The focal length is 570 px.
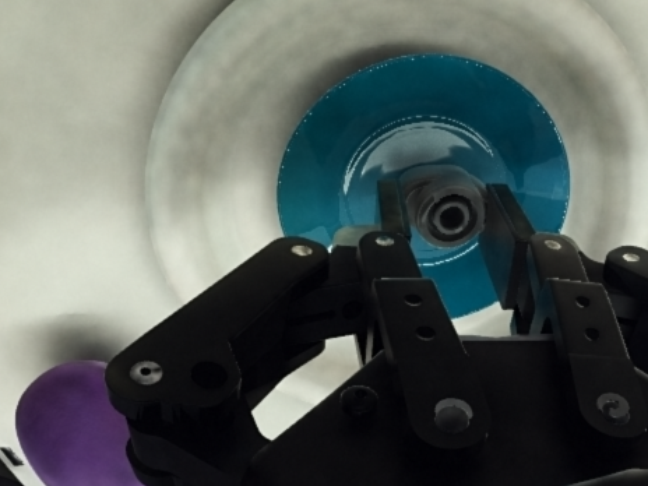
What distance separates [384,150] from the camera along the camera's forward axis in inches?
7.28

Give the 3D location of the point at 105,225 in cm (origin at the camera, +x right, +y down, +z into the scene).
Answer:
(-8.5, -0.5, 21.1)

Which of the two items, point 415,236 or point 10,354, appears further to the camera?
point 10,354

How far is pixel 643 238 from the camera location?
180mm

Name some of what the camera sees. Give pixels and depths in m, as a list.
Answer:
- small grey knob (428,190): 0.159 m

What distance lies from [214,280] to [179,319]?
0.103m

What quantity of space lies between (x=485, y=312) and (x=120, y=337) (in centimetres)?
15.3

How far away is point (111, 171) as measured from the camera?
0.199 meters

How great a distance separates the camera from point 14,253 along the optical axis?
0.221 metres

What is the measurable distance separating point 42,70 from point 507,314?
19.8 cm

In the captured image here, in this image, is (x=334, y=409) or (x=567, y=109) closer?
(x=334, y=409)

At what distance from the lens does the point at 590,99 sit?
16.5cm

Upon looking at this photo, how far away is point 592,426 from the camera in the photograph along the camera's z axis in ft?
0.243

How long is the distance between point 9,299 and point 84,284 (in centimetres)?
4.5

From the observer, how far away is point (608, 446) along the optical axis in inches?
2.89

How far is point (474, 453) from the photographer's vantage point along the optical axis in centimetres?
7.4

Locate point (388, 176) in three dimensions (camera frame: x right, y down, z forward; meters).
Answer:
(0.022, -0.022, 0.189)
